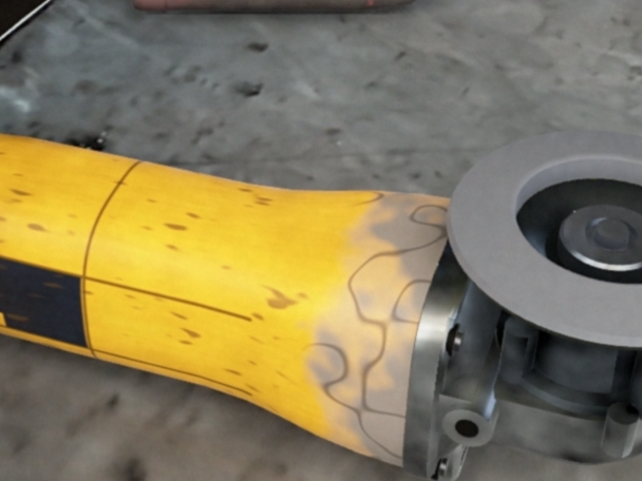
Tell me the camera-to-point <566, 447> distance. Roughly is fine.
That's 43 cm.
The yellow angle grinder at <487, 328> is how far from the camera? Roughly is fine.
43 cm from the camera.
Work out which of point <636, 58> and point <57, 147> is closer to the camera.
Point <57, 147>, I think.
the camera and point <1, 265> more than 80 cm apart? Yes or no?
no
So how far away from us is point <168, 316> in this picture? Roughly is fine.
Point <168, 316> sits about 45 cm away.
